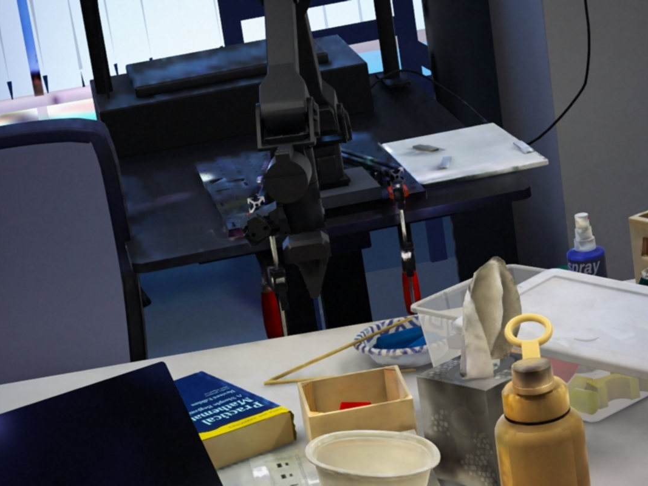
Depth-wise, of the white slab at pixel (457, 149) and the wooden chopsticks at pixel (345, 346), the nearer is the wooden chopsticks.
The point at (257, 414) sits 8.8 feet from the camera.
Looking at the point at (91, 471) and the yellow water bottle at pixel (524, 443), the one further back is the point at (91, 471).
